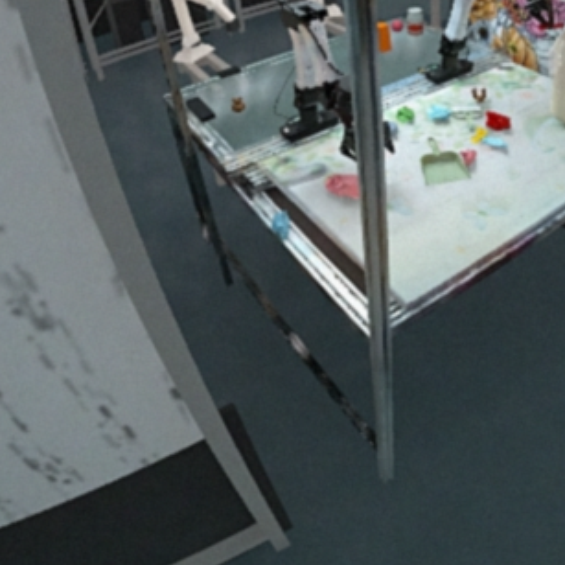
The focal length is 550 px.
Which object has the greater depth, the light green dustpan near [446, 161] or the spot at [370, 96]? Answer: Farther: the light green dustpan near [446, 161]
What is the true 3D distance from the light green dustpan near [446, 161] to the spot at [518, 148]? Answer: About 0.8 ft, straight-line.
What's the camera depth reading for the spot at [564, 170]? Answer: Around 4.5 ft.
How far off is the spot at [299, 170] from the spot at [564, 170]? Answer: Estimated: 2.5 ft.
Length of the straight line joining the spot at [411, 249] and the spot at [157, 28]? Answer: 3.4 ft or so.
